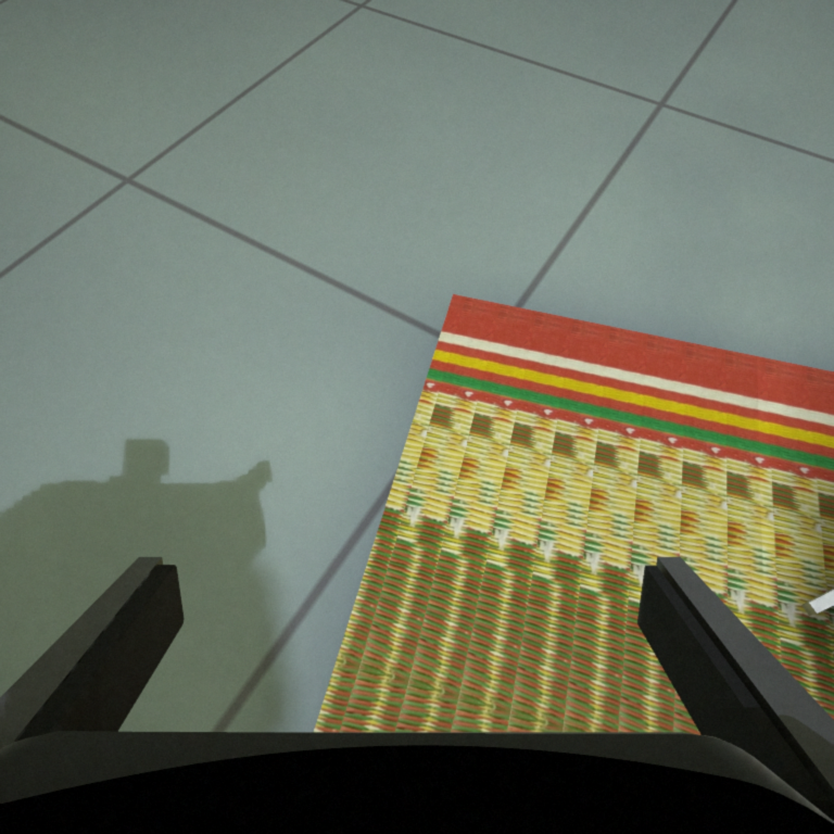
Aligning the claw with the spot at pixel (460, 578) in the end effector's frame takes 37 millimeters to the right and 199 millimeters down.
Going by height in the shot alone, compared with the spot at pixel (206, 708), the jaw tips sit higher.
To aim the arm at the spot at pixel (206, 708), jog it 151 millimeters to the left and 264 millimeters down.
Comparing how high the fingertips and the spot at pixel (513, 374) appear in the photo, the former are lower.
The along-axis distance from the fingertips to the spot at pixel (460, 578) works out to 312 millimeters.
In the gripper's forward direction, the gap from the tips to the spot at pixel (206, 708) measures 245 millimeters.
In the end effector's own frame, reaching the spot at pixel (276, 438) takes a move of 128 millimeters to the left, 114 millimeters down and 407 millimeters forward.
